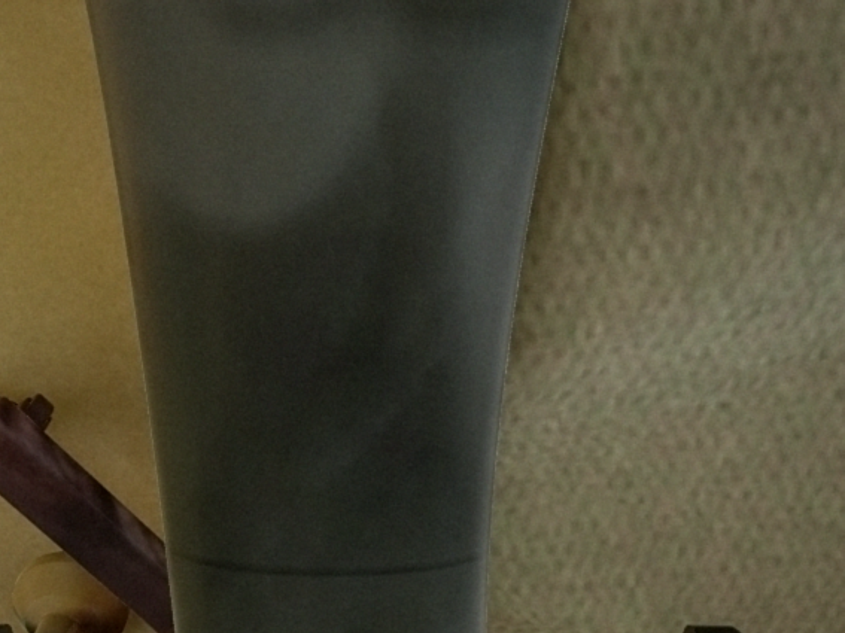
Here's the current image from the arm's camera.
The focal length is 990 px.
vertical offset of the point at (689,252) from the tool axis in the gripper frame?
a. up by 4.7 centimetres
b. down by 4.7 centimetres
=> a
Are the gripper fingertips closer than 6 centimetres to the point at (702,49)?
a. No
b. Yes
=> a
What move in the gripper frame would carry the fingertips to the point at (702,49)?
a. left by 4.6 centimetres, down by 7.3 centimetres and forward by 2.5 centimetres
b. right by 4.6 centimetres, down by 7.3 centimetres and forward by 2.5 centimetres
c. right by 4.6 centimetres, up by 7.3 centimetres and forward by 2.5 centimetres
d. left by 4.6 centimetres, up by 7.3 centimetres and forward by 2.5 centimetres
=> c
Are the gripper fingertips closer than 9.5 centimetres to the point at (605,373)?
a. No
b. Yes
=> b
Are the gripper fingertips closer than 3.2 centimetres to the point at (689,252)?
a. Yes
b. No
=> b
